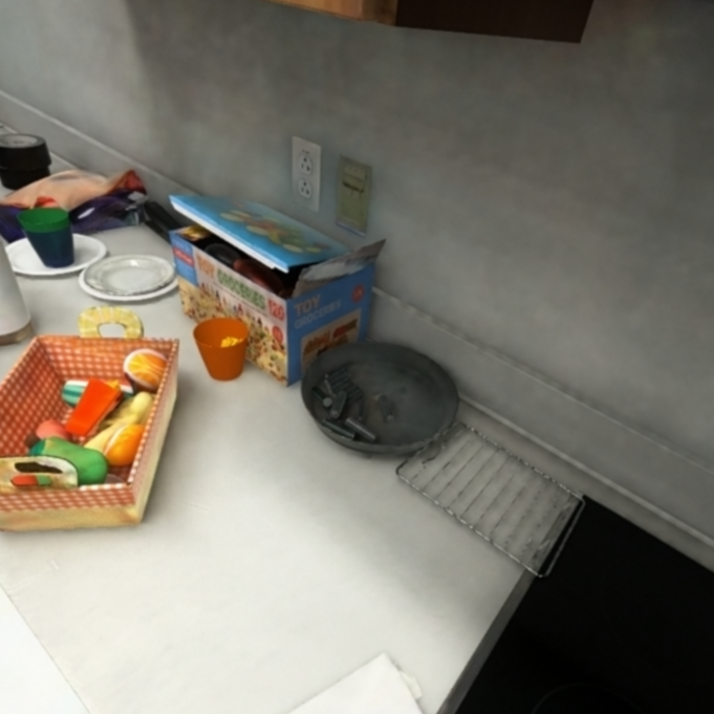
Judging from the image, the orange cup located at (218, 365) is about 99 millimeters long.
